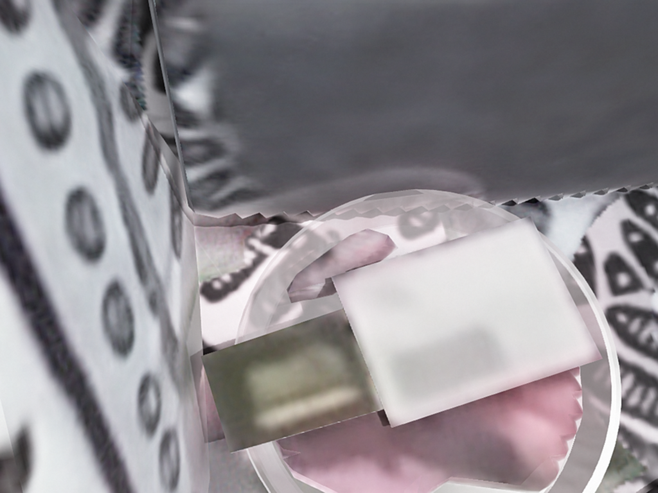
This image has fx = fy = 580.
The distance from the camera to the white rectangular block at 414,361 is 13.1cm.
Of the spot at pixel 338,1 and the spot at pixel 428,129, the more remote from the camera is the spot at pixel 428,129.
A string stretched from the spot at pixel 484,69 to the white rectangular block at 414,361 would measure 6.4cm.
Ranking the spot at pixel 581,2 and the spot at pixel 311,404 by depth, the farther comes out as the spot at pixel 311,404.
